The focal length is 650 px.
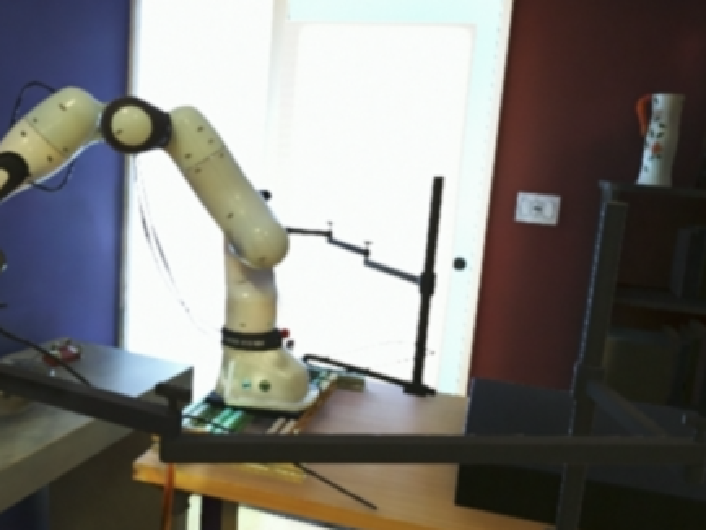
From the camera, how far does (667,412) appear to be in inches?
54.12

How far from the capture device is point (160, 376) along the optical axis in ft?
5.348

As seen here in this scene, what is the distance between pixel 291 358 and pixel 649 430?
75.7cm

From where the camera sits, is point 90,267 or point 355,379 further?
point 90,267

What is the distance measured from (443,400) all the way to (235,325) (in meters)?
0.557

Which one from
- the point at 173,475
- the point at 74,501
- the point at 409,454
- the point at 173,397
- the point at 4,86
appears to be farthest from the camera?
the point at 74,501

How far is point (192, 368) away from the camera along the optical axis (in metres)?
1.728

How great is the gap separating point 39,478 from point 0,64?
3.263ft

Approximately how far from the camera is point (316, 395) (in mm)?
1376

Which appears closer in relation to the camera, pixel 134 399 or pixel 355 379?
pixel 134 399

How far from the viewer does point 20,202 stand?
1676mm

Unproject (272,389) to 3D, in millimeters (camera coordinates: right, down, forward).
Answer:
(-166, 255, 1327)

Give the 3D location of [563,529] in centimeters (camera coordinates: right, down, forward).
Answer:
(31.5, 39.7, 99.4)

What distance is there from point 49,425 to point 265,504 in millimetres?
525

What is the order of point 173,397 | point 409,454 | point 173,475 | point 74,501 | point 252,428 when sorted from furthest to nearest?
point 74,501 → point 252,428 → point 173,475 → point 409,454 → point 173,397

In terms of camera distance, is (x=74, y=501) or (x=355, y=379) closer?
(x=355, y=379)

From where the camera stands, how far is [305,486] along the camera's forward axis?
1.120 metres

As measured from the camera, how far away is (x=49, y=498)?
6.238ft

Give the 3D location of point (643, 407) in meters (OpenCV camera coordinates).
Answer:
(0.606, 0.298, 1.390)

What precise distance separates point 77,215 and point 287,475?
1.162 m

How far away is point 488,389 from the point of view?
1417 mm

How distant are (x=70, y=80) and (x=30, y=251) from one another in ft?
1.619

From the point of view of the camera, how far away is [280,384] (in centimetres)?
132.4
